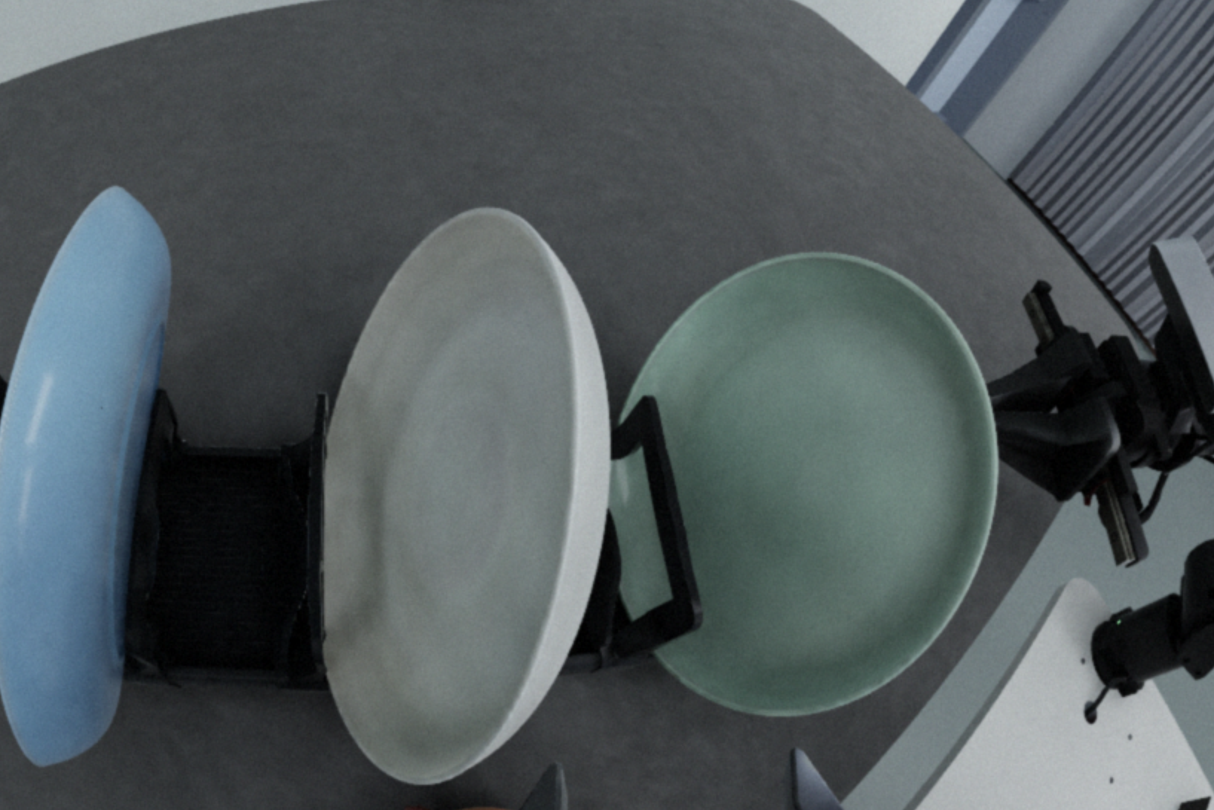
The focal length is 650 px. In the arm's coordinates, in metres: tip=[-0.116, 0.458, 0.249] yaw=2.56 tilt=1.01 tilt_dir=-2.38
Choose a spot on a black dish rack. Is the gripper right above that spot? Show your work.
Black dish rack: pixel (245, 550)
Going straight down, the gripper lands at: (520, 772)
Error right in the picture ~ -0.140 m
Error up in the picture ~ 0.080 m
Picture right, in the arm's axes = (cos(yaw), sin(yaw)) = (cos(2.56), sin(2.56)) = (-0.836, 0.549)
Picture up, in the arm's axes = (-sin(yaw), cos(yaw)) = (-0.549, -0.836)
Move = error right * picture right + error up * picture up = -0.140 * (-0.836, 0.549) + 0.080 * (-0.549, -0.836) = (0.073, -0.144) m
New position = tip + move = (-0.116, 0.458) + (0.073, -0.144) = (-0.043, 0.314) m
Length of the move = sqrt(0.073**2 + (-0.144)**2) = 0.161 m
Lined up (within 0.02 m)? 0.161 >= 0.02, so no
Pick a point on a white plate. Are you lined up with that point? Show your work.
White plate: pixel (450, 495)
Going straight down, the gripper lands at: (520, 772)
Error right in the picture ~ -0.047 m
Error up in the picture ~ 0.095 m
Picture right, in the arm's axes = (cos(yaw), sin(yaw)) = (cos(2.56), sin(2.56)) = (-0.836, 0.549)
Picture up, in the arm's axes = (-sin(yaw), cos(yaw)) = (-0.549, -0.836)
Move = error right * picture right + error up * picture up = -0.047 * (-0.836, 0.549) + 0.095 * (-0.549, -0.836) = (-0.013, -0.105) m
New position = tip + move = (-0.116, 0.458) + (-0.013, -0.105) = (-0.129, 0.353) m
Length of the move = sqrt((-0.013)**2 + (-0.105)**2) = 0.106 m
Lined up (within 0.02 m)? 0.106 >= 0.02, so no
